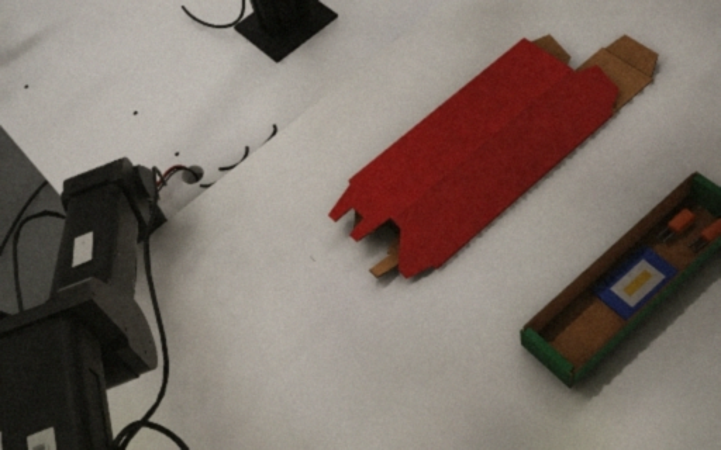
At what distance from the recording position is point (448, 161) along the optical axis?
0.847 metres

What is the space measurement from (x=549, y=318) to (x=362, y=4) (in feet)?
1.610

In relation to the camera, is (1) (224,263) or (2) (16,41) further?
(2) (16,41)

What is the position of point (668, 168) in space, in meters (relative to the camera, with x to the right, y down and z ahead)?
(0.302, -0.056, 0.837)

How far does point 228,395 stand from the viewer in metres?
0.787

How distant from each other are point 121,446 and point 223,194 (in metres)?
0.426

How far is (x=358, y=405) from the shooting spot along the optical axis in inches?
29.98

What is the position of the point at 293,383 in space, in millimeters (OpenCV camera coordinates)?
(-61, 146, 783)

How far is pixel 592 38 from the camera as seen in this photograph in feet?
3.081

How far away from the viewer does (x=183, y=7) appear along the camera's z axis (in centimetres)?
109.4

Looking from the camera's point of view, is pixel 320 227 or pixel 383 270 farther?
pixel 320 227

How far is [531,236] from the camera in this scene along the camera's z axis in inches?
32.35

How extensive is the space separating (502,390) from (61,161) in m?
0.585

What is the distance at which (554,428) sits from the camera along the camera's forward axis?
722mm

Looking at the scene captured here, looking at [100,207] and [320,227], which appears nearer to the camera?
[100,207]

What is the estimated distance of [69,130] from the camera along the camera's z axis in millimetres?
1029

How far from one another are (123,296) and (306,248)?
0.933 ft
